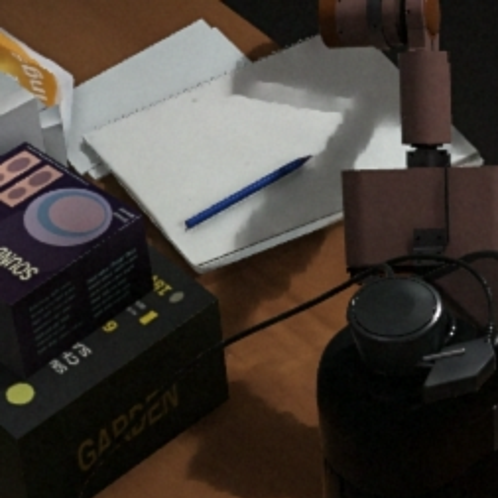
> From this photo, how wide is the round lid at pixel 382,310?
Around 0.08 m
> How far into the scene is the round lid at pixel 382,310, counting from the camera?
Around 2.89 m
